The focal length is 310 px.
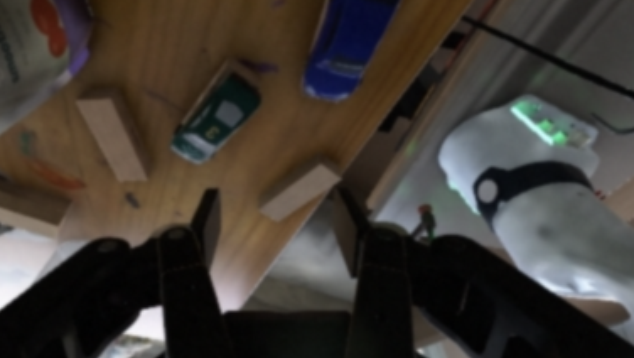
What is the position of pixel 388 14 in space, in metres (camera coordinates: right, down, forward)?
(0.030, -0.077, 0.151)

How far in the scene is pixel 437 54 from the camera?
1273 millimetres

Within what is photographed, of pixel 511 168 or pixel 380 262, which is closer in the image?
pixel 380 262

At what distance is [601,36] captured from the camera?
0.461 meters

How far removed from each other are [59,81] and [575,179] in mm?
516

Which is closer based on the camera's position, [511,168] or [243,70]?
[243,70]

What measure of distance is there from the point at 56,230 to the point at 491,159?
52.2 centimetres

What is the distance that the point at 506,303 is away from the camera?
8.4cm

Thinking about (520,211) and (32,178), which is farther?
(520,211)

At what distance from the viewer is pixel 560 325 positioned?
2.98 inches

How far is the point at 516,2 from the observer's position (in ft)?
1.416

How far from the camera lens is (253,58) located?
191 millimetres

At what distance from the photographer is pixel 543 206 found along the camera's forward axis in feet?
1.337

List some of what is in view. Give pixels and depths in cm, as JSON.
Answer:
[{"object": "toy green car", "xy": [228, 100], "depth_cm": 17.5}, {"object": "toy blue car", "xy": [346, 46], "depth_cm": 15.7}, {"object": "wooden block", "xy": [5, 186], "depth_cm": 23.0}]

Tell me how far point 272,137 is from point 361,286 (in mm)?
177

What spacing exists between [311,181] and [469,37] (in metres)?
0.352

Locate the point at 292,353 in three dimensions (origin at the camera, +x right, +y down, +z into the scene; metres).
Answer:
(-0.006, 0.034, 0.063)

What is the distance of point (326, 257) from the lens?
1470 mm
